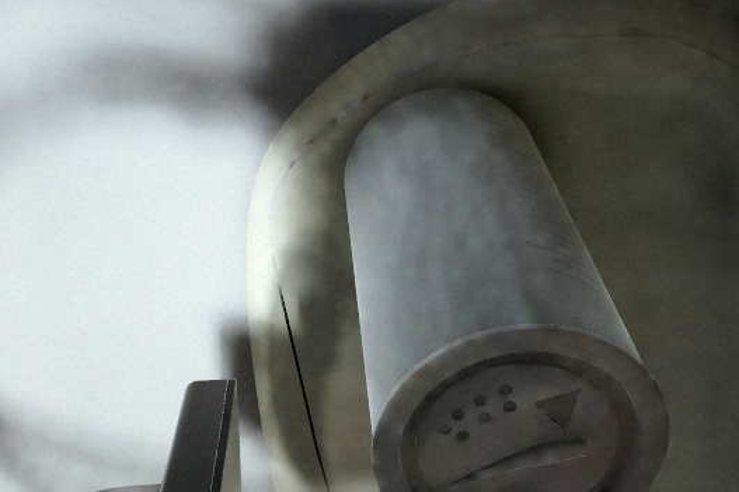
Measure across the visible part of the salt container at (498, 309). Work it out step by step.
Physical size ≈ 3.9 cm
Opposite edges: (357, 308), (604, 283)
Size in pixels = sqrt((604 - 357)^2 + (308 - 283)^2) = 248 px
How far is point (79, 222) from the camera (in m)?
0.240
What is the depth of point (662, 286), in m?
0.242
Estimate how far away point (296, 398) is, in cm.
25.7
